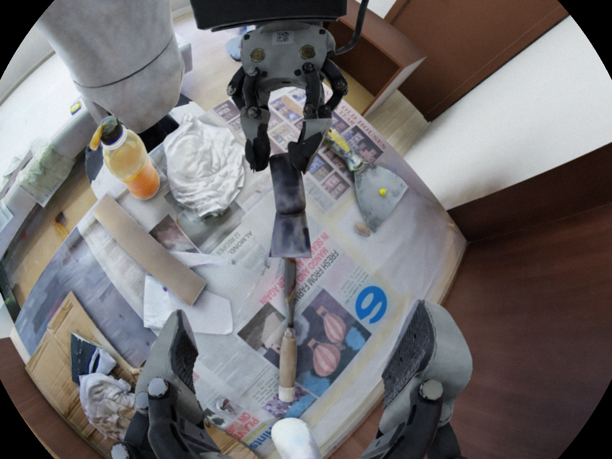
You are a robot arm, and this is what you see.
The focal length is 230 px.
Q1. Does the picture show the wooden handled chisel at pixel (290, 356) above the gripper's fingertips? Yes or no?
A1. No.

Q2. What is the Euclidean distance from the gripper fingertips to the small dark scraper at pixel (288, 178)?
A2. Roughly 11.0 cm.

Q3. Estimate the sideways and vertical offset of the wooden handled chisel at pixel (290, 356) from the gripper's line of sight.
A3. Move the gripper 1.6 cm left and 22.3 cm down.

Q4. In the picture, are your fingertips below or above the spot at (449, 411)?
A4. The fingertips appear above the spot at (449, 411) in the picture.

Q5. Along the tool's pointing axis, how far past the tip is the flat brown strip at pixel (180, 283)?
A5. The flat brown strip at pixel (180, 283) is 14.3 cm ahead.

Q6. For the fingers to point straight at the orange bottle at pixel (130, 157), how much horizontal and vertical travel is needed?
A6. It needs 19.9 cm left and 5.5 cm up.

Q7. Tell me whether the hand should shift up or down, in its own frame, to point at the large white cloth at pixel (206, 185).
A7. In gripper coordinates, pointing straight at the large white cloth at pixel (206, 185) requires the gripper to move down.

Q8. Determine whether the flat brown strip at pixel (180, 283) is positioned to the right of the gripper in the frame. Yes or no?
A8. no

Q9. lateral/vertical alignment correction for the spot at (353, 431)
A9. Roughly 9.4 cm right and 39.3 cm down.

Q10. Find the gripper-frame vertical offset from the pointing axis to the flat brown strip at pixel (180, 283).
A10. For the arm to point straight at the flat brown strip at pixel (180, 283), its up/down shift in the gripper's frame is 12.9 cm down.

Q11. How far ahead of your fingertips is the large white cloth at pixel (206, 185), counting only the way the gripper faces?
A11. 23.7 cm along the approach axis.

